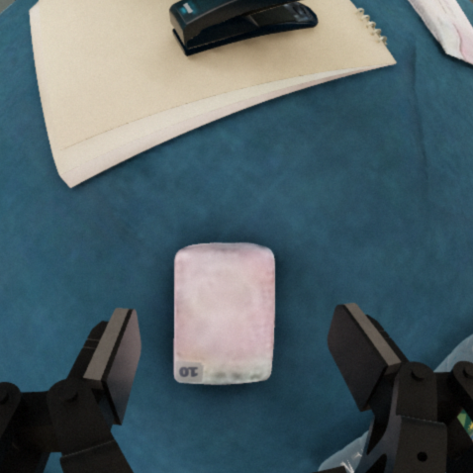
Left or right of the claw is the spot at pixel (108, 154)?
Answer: left
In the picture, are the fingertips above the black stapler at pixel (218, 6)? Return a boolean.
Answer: false
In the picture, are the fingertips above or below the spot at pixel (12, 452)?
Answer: above
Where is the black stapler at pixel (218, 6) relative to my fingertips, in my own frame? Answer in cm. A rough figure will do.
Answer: left by 0 cm, up by 16 cm, forward by 9 cm
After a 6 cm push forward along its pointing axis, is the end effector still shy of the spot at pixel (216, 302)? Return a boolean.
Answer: false
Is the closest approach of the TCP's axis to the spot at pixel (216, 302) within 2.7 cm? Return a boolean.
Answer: true
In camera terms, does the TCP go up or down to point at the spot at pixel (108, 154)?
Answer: up
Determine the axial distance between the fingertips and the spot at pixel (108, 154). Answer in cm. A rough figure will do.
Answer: approximately 9 cm
